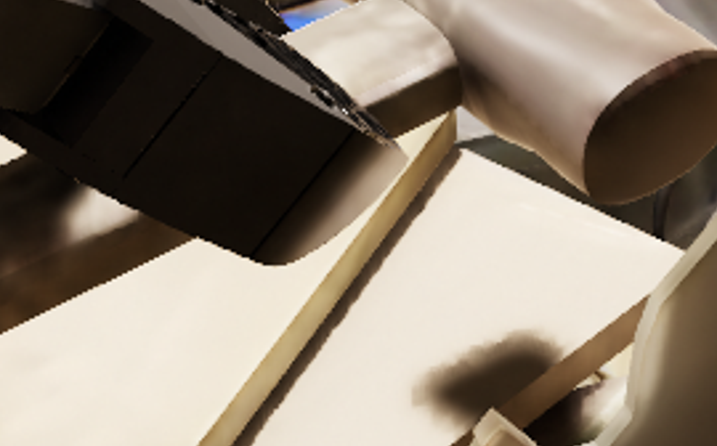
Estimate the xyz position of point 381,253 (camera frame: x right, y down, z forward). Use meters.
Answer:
(0.006, 0.007, 0.488)

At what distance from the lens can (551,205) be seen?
0.499 meters

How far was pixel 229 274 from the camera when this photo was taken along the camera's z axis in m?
0.463

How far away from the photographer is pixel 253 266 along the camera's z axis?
46.4 cm

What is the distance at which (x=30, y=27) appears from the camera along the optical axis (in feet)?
0.848

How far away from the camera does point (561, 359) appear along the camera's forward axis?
1.479ft

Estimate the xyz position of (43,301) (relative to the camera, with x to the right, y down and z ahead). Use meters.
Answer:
(-0.051, 0.013, 0.328)

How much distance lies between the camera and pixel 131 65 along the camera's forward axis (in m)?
0.274

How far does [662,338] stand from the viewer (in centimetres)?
24.4

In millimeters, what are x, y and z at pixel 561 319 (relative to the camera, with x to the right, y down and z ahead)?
(47, 22, 462)

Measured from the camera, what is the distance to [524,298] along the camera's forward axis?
470mm

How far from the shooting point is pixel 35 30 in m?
0.260
